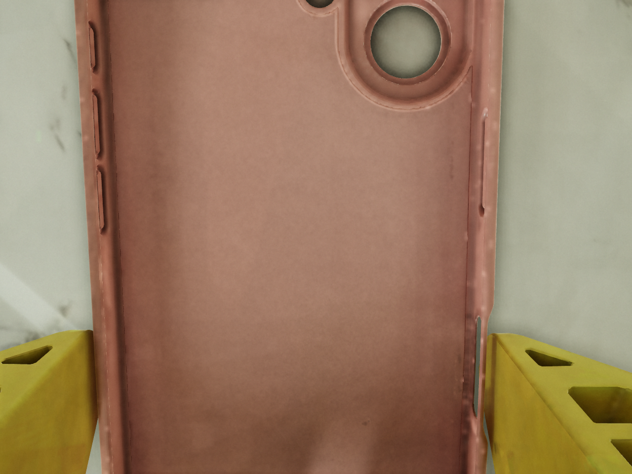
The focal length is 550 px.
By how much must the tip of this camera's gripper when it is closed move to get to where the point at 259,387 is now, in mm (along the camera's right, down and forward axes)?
(-7, 9, 2)

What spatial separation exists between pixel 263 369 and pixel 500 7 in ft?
0.264

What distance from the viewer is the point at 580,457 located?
72 mm

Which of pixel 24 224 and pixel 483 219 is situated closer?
pixel 483 219

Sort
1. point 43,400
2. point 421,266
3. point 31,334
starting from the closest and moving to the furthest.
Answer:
point 43,400
point 421,266
point 31,334

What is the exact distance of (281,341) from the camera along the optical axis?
11.1 cm

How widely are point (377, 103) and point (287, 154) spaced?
0.065 ft

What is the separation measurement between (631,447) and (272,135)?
0.077 metres

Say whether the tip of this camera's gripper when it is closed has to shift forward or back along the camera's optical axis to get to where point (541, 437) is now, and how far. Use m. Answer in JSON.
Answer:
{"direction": "back", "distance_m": 0.027}

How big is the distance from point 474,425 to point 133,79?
0.310ft

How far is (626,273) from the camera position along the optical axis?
12.7 centimetres

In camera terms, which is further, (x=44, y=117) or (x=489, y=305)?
(x=44, y=117)

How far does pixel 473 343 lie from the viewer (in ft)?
0.360

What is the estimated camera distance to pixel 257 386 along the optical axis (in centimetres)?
11.2

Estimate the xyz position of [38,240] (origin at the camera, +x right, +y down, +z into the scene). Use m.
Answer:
(-0.064, 0.001, 0.126)

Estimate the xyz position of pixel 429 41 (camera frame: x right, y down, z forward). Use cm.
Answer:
(2.5, -4.3, 12.0)

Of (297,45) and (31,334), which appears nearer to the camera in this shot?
(297,45)

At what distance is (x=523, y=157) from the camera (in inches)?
4.85

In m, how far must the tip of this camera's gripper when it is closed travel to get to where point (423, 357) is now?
0.026

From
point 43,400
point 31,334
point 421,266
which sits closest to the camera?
point 43,400

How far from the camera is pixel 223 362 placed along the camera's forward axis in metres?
0.111

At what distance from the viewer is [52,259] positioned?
0.414 feet

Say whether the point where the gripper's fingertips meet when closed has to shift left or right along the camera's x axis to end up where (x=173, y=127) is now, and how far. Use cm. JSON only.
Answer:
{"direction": "left", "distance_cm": 2.3}

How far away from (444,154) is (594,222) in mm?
45

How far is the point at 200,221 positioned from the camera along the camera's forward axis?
108 mm

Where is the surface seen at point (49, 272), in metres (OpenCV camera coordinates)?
(-0.062, 0.008, 0.127)

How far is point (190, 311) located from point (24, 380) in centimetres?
3.3
